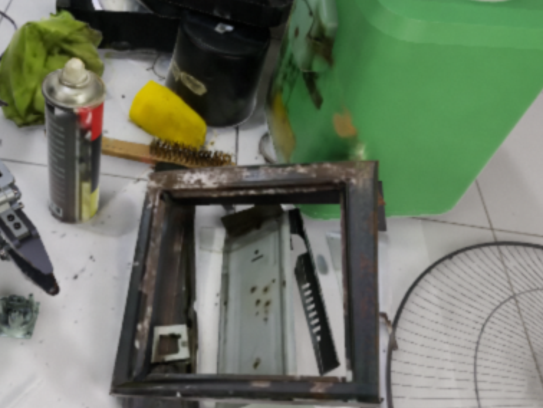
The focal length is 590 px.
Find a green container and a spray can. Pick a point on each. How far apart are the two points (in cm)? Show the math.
Green container: pixel (390, 55), depth ~ 61.5 cm
Spray can: pixel (75, 89), depth ~ 61.6 cm
Offset in the image plane ~ 33.0 cm
Depth offset = 61.6 - 61.5 = 0.1 cm
Total distance = sqrt(offset in the image plane**2 + depth offset**2) = sqrt(33.0**2 + 0.1**2) = 33.0 cm
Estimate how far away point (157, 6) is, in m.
0.886
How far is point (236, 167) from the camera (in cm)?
71.8
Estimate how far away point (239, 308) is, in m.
0.700
